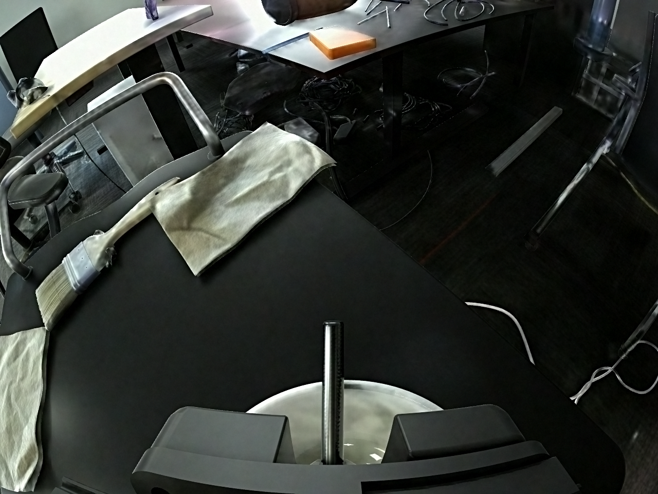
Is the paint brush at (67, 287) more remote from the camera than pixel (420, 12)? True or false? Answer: false
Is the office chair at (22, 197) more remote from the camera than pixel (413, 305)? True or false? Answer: true
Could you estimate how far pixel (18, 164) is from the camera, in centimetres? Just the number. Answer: 26.7
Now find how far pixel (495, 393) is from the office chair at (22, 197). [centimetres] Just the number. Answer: 89.2
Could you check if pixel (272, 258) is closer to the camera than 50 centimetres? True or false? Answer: true
